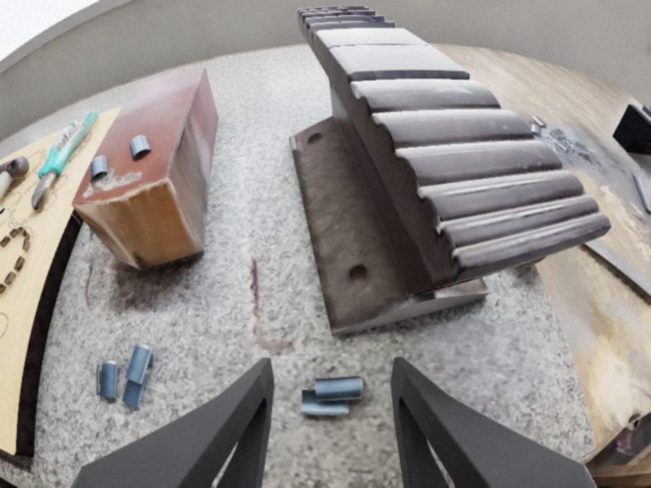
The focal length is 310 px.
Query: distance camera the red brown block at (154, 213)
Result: 15.9 centimetres or so.
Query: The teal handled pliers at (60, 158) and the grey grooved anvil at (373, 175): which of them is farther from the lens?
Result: It's the teal handled pliers.
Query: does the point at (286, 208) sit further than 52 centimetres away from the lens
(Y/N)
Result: N.
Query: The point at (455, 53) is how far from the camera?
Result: The point at (455, 53) sits about 51.0 centimetres away.
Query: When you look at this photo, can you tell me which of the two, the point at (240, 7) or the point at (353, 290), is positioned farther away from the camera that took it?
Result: The point at (240, 7) is the more distant one.
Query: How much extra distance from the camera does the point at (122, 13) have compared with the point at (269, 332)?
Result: Roughly 29.5 centimetres farther from the camera.
